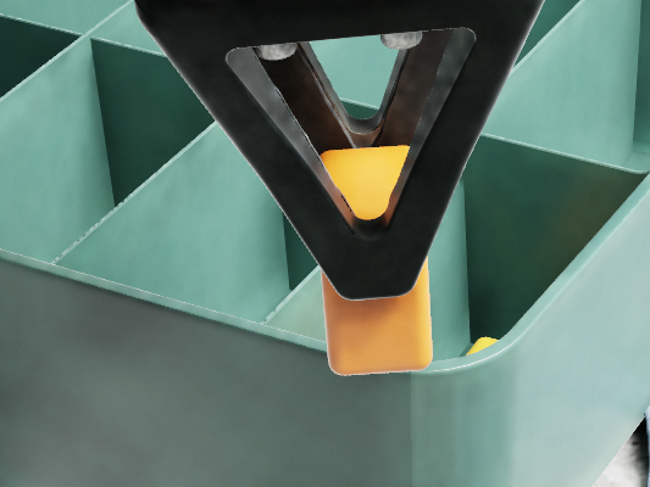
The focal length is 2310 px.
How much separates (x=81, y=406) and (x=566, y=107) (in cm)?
17.8

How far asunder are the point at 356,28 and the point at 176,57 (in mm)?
30

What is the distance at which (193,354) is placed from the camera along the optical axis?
1.672 feet

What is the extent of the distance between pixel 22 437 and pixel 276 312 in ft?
0.267

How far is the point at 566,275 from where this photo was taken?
504 mm

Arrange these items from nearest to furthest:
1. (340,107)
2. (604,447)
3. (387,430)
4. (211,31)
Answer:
(211,31)
(340,107)
(387,430)
(604,447)

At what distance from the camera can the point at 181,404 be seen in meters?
0.523

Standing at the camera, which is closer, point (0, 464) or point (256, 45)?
point (256, 45)

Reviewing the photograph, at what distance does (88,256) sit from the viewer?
1.834 ft

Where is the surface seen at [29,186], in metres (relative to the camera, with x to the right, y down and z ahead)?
(-0.081, -0.016, 0.634)

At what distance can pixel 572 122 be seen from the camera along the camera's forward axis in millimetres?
652

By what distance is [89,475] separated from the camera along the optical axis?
560 millimetres

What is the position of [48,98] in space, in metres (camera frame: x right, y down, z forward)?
(-0.076, -0.040, 0.632)

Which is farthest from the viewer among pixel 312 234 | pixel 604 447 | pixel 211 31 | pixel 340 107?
pixel 604 447

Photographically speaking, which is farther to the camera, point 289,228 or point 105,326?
point 289,228

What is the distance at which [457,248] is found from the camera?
1.983 feet

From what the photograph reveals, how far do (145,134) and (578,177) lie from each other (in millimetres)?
136

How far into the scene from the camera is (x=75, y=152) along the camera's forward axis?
2.129 ft

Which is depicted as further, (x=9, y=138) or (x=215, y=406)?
(x=9, y=138)

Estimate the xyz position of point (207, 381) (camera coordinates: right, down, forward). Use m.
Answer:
(-0.026, 0.031, 0.513)

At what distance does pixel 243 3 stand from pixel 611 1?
30.3cm

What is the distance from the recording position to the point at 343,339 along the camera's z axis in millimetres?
435

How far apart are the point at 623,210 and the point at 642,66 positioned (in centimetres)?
16.9
